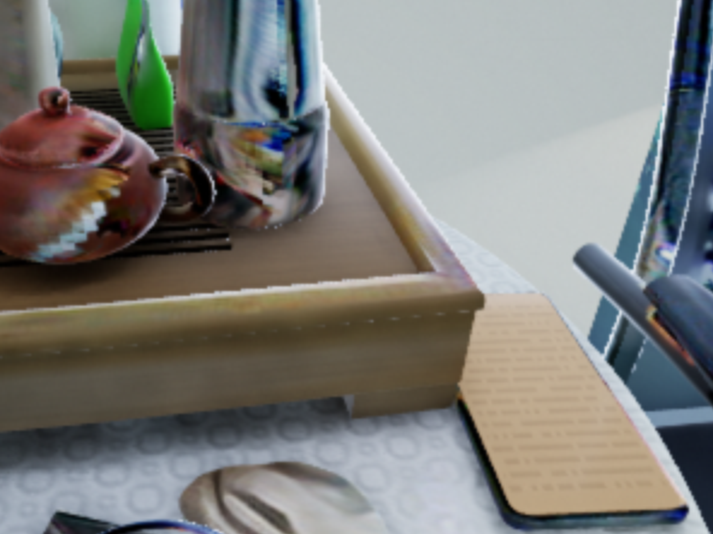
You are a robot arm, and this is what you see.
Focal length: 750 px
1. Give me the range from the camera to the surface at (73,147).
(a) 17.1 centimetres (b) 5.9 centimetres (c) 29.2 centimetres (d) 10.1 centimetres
c
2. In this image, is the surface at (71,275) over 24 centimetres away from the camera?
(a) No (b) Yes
b
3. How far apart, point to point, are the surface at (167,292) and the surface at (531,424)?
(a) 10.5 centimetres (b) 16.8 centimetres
b
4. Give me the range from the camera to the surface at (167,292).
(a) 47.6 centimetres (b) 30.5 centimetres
b
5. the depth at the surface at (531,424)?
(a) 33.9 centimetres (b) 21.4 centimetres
a
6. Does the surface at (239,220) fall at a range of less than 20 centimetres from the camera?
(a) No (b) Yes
a
